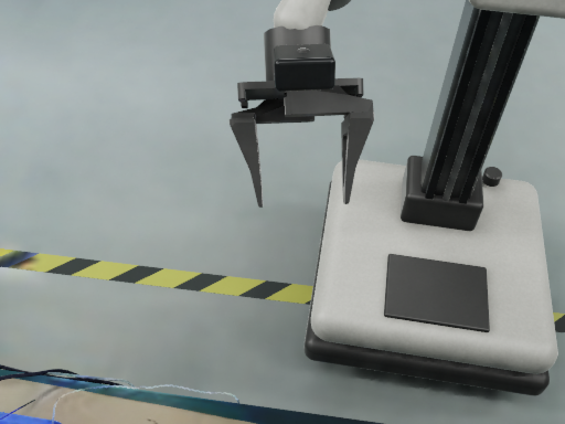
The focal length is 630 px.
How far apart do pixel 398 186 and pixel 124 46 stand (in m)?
1.129

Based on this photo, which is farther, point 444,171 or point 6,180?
point 6,180

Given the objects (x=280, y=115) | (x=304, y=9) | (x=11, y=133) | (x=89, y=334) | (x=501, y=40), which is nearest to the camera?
(x=304, y=9)

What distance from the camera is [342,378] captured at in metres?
1.345

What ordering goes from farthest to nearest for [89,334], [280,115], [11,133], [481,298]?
[11,133] → [89,334] → [481,298] → [280,115]

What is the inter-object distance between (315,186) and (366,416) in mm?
642

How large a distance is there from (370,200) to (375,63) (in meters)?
0.806

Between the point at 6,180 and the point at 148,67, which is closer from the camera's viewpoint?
the point at 6,180

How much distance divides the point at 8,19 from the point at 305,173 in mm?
1226

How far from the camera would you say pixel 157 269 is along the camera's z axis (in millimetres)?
1512

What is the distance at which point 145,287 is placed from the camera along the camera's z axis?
4.855 ft

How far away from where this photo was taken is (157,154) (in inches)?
69.41

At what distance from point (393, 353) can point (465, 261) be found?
242mm

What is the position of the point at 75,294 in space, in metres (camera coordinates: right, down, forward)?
(-0.480, 0.191, 1.464)

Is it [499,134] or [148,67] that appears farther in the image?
[148,67]

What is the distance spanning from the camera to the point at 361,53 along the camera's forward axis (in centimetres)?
208.4

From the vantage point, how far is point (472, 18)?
98.6 cm

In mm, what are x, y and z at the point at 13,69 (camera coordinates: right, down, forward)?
(-848, -451, 1990)

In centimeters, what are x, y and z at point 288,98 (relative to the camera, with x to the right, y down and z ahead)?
(0.5, -9.0, 50.4)

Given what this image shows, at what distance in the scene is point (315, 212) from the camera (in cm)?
163.9

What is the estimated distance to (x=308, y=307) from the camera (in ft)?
4.775

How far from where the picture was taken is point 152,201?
1651mm

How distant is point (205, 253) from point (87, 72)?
0.818 m
